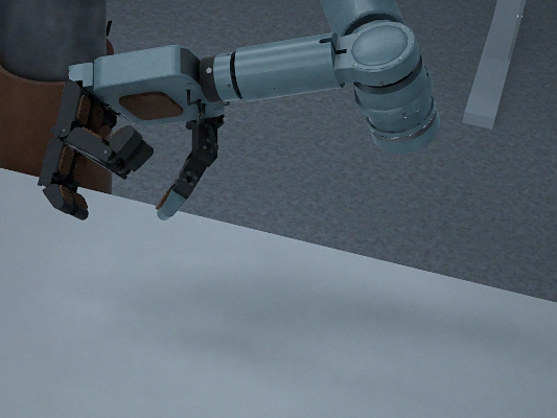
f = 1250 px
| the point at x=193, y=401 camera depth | 1.24 meters. |
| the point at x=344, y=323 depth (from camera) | 1.35 meters. |
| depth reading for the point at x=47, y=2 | 1.47 meters. |
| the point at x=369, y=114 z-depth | 1.08 meters. |
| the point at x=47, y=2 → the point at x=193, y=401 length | 0.53 meters. |
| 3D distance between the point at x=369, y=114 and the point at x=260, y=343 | 0.33 meters. |
